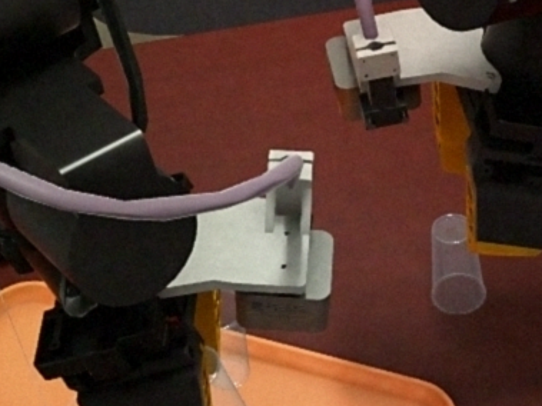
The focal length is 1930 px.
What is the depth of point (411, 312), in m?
1.118
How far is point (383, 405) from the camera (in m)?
1.065
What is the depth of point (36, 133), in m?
0.753
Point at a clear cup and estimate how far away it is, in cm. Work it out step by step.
Pixel: (469, 290)
Endpoints: (459, 214), (459, 314)
Size in the image = 314 - 214 = 100 px
Actual size ≈ 6.0 cm
Distance = focal length · actual size / size in the image = 1930 · 6.0 / 100 = 115.8 cm
